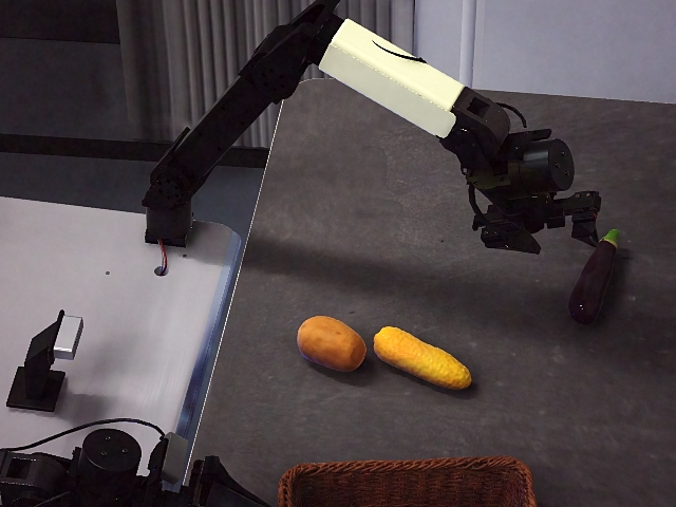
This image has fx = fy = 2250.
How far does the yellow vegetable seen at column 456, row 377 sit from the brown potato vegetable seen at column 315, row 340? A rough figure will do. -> 0.2 m
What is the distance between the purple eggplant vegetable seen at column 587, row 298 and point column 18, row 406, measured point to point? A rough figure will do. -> 0.7 m
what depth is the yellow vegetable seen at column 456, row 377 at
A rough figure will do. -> 2.7 m
